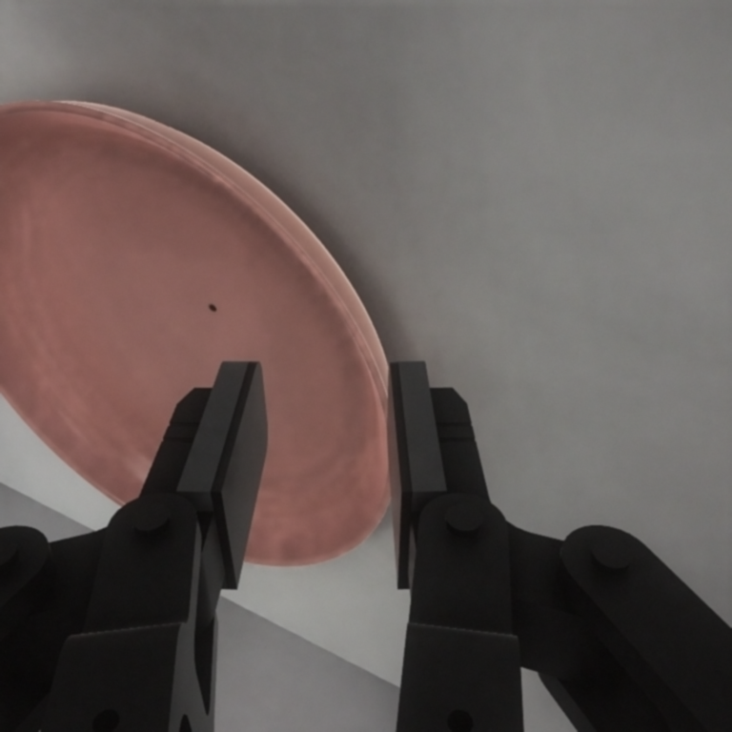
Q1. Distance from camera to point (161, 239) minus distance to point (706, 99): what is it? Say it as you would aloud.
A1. Ninety-four millimetres

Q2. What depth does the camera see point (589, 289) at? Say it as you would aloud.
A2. One hundred eighty-eight millimetres

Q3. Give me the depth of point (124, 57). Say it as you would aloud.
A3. Two hundred eight millimetres

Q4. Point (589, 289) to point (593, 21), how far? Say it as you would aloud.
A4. Sixty-seven millimetres

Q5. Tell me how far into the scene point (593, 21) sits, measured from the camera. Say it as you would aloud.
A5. One hundred fifty millimetres

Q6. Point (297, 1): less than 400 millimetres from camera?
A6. Yes

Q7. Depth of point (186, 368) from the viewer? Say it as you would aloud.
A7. Two hundred eighty-two millimetres

